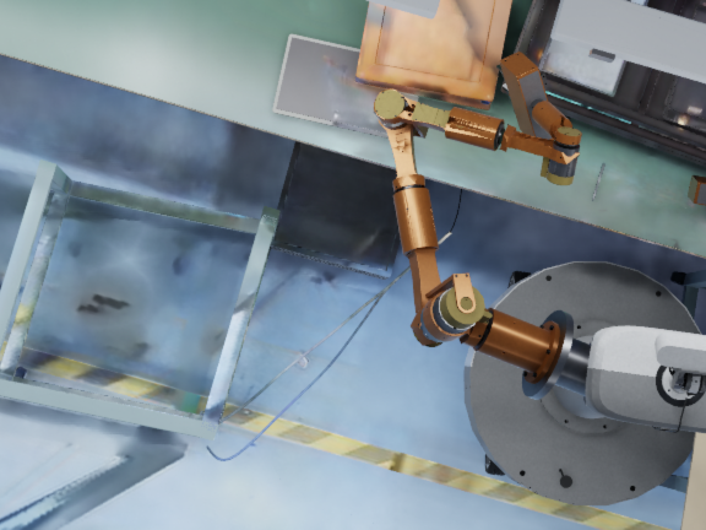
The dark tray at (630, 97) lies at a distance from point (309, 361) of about 4 ft.
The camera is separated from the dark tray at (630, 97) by 14 ft.
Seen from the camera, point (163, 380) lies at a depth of 17 ft.
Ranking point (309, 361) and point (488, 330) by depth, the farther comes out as point (309, 361).
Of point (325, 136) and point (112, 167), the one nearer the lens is point (325, 136).
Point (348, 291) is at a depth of 17 ft.
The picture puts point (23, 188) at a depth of 17 ft.
